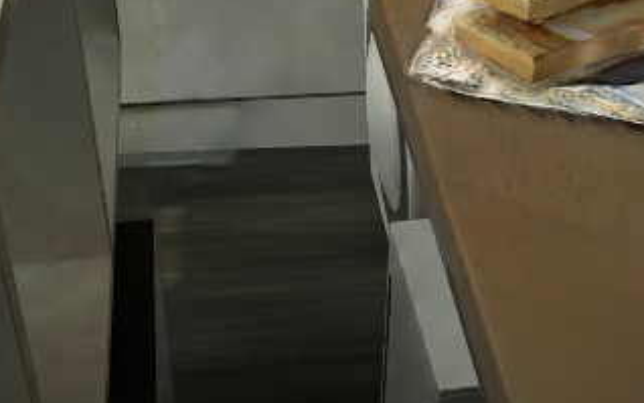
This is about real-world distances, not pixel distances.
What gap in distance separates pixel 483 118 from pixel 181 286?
1.101m

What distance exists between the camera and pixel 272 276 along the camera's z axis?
154.4 centimetres

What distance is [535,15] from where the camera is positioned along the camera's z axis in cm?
47.0

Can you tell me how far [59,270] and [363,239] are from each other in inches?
35.55

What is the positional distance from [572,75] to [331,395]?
3.044 feet

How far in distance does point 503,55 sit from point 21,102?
12.49 inches

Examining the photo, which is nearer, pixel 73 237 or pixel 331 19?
pixel 73 237

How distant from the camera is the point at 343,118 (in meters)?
1.814

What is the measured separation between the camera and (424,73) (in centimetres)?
49.6

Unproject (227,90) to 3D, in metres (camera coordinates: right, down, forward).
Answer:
(-0.157, -0.186, 1.799)

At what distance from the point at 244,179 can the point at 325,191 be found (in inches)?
5.25

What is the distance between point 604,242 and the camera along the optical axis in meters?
0.404

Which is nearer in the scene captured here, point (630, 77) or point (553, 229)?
point (553, 229)

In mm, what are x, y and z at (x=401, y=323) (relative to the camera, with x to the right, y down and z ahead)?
(72, 109, 972)

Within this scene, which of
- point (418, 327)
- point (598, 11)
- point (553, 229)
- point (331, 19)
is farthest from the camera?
point (331, 19)

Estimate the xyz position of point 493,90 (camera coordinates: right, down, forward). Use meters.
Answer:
(0.078, -0.051, 0.486)

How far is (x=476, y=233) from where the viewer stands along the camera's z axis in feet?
1.339

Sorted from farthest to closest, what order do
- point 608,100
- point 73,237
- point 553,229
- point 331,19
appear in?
point 331,19
point 73,237
point 608,100
point 553,229

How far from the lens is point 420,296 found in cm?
91.6

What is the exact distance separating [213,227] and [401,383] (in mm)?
687

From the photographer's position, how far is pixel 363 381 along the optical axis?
54.51 inches

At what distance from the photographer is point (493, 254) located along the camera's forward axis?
0.399 meters
